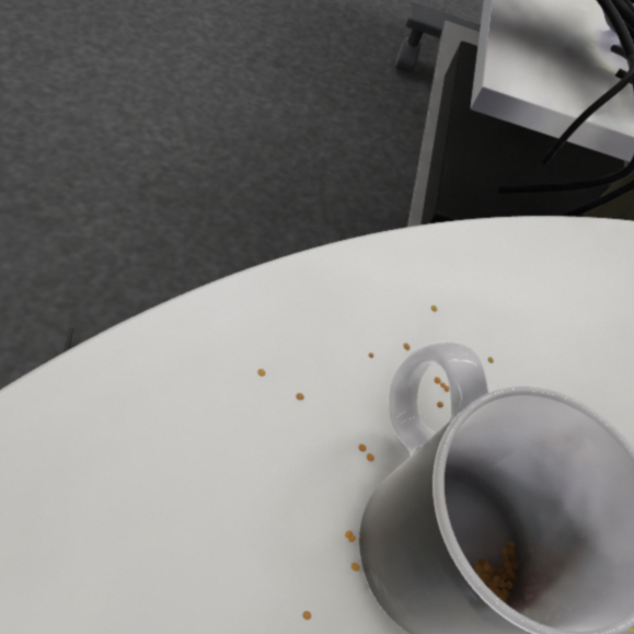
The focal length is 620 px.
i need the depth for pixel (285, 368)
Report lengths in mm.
Close to 333 millimetres.

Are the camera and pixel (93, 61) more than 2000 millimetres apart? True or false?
false

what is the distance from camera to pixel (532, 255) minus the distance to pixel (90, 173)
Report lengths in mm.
Close to -844 millimetres.

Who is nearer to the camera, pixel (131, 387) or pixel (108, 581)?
I'd say pixel (108, 581).

